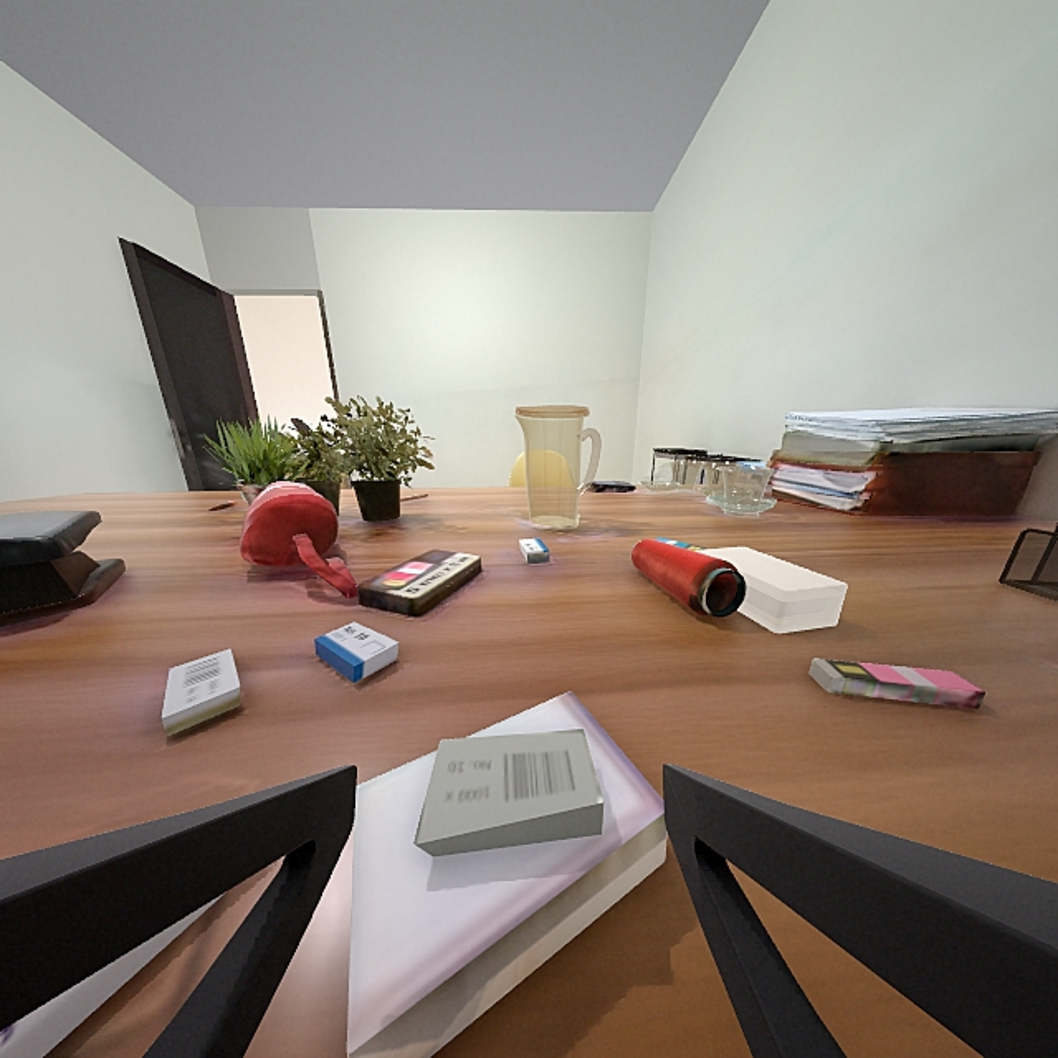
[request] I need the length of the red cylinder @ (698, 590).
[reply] 11.0 centimeters
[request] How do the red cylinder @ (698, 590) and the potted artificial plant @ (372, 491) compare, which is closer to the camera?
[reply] The red cylinder
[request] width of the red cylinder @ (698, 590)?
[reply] 4.6 centimeters
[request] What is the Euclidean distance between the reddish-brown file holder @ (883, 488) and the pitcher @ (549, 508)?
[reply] 66.5 centimeters
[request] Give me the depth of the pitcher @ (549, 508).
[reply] 52.3 centimeters
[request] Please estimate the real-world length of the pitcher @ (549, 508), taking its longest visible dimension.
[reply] 20.3 centimeters
